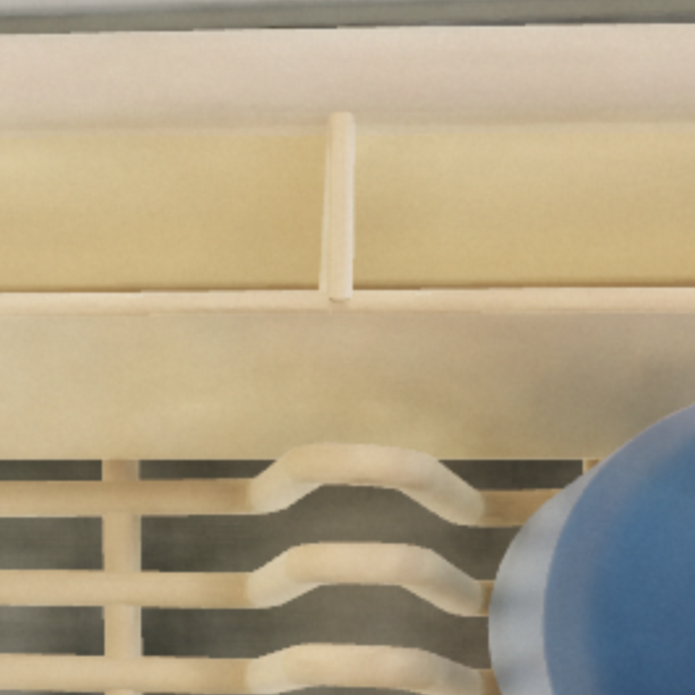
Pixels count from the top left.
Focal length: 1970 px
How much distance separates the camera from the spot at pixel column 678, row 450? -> 12.5 cm.
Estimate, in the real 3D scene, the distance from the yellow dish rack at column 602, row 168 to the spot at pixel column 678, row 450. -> 5.2 cm.
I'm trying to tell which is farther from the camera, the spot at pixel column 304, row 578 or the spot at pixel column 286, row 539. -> The spot at pixel column 286, row 539.
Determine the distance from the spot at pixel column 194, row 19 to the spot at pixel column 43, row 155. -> 1.8 cm.
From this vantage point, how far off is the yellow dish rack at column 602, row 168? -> 17.2 cm.
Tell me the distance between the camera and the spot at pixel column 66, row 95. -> 15.7 cm.
